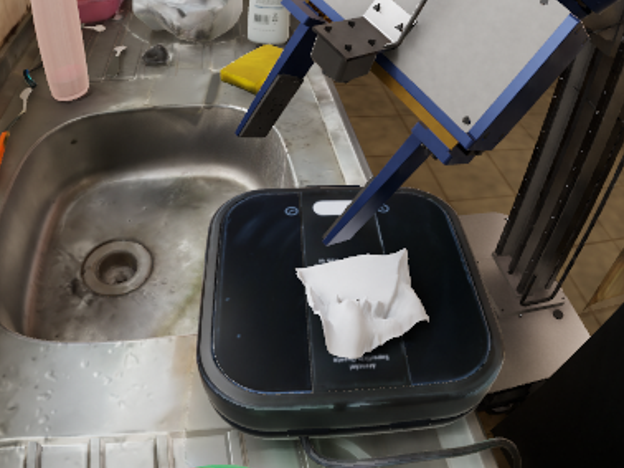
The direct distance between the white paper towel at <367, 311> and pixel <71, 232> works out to 47 centimeters.
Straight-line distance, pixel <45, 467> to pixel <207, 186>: 46 centimeters.
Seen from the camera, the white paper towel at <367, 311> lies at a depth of 32 centimeters.
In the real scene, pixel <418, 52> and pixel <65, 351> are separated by 35 centimeters, point to point.
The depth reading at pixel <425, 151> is 27 centimeters.
